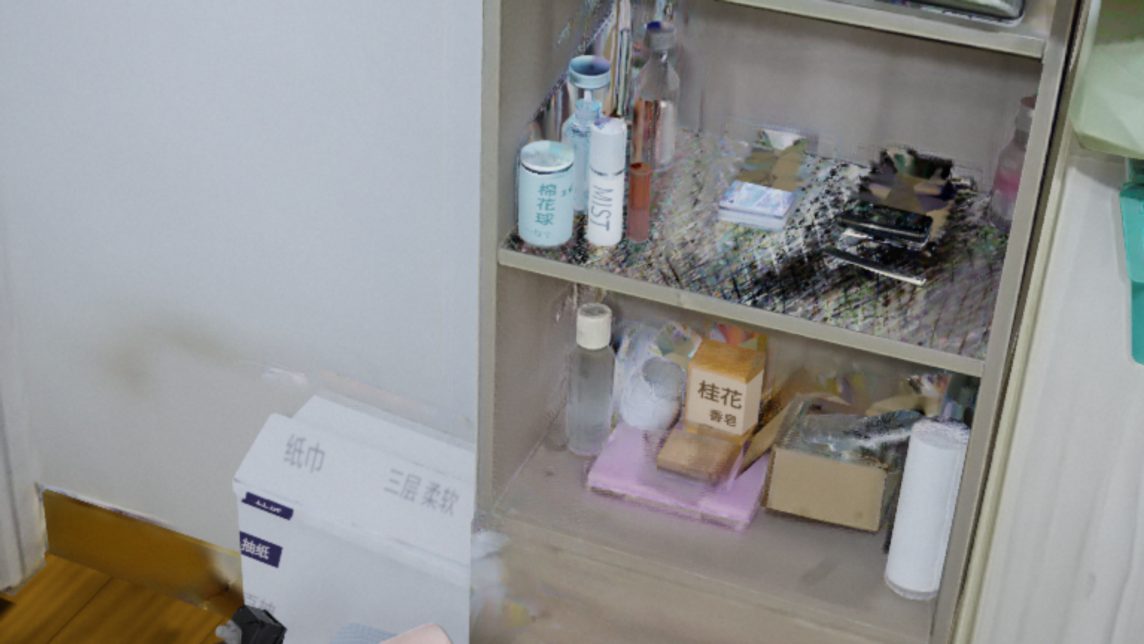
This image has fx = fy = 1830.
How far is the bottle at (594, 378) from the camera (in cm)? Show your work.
Real size ~ 4.7 cm
Edge pixels: (567, 377), (613, 379)
Size in pixels = sqrt((613 - 567)**2 + (379 - 377)**2) = 46 px
Distance from the camera = focal length * real size / size in pixels = 1830 * 4.7 / 46 = 187.0 cm
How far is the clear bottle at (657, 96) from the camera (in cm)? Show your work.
Real size ~ 4.2 cm
Edge pixels: (634, 95), (677, 98)
Size in pixels = sqrt((677 - 634)**2 + (98 - 95)**2) = 43 px
Distance from the camera = focal length * real size / size in pixels = 1830 * 4.2 / 43 = 178.7 cm
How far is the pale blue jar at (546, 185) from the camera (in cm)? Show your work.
Real size ~ 9.9 cm
Edge pixels: (546, 140), (546, 248)
Size in pixels = 248 - 140 = 108 px
Distance from the camera = focal length * real size / size in pixels = 1830 * 9.9 / 108 = 167.8 cm
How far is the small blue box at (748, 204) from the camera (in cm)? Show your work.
Real size ~ 7.0 cm
Edge pixels: (721, 198), (793, 214)
Size in pixels = sqrt((793 - 721)**2 + (214 - 198)**2) = 74 px
Distance from the camera = focal length * real size / size in pixels = 1830 * 7.0 / 74 = 173.1 cm
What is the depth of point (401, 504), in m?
1.989
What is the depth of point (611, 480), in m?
1.876
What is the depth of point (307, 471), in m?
2.029
